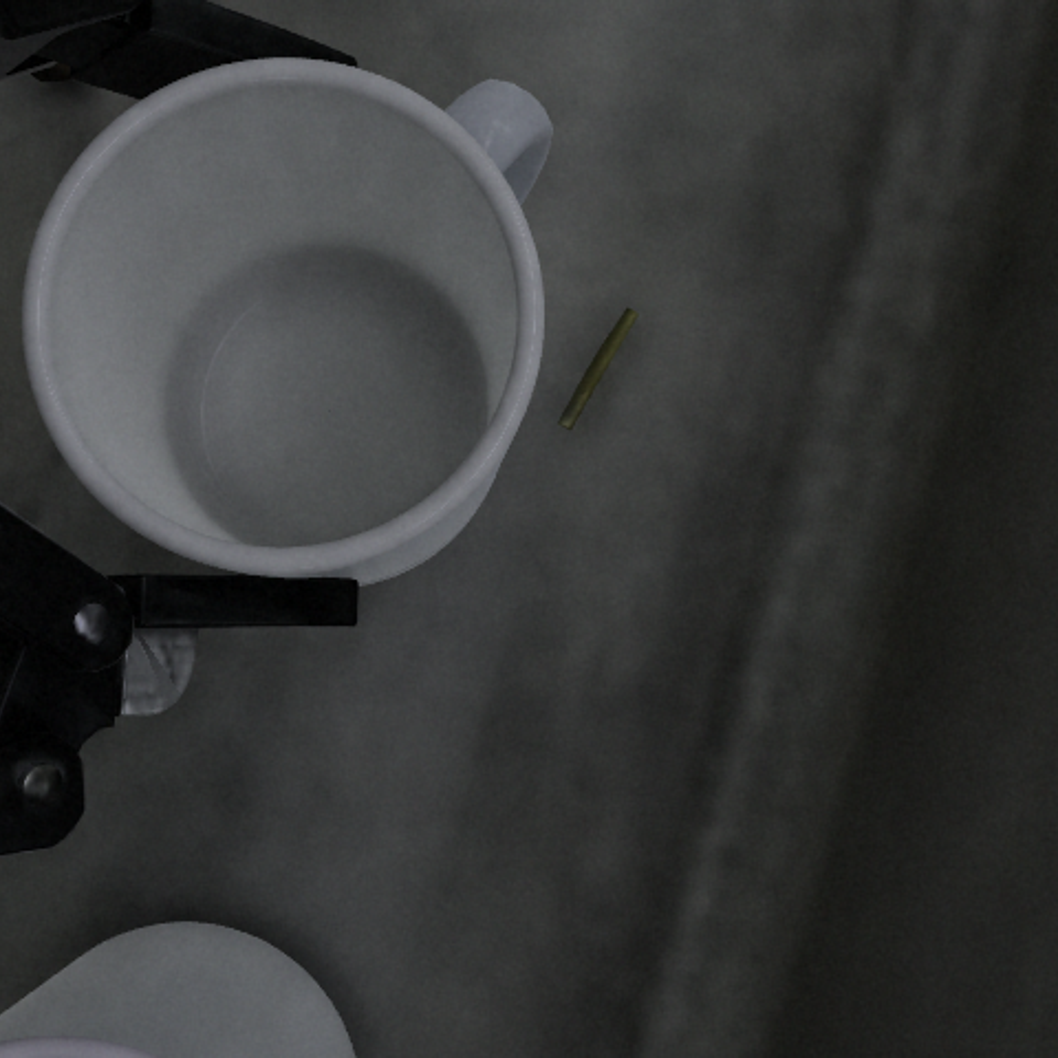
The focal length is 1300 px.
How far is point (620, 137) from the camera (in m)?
0.283
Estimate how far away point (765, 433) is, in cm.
27.6
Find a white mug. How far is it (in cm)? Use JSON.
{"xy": [320, 221], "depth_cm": 22.9}
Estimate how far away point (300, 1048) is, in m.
0.230
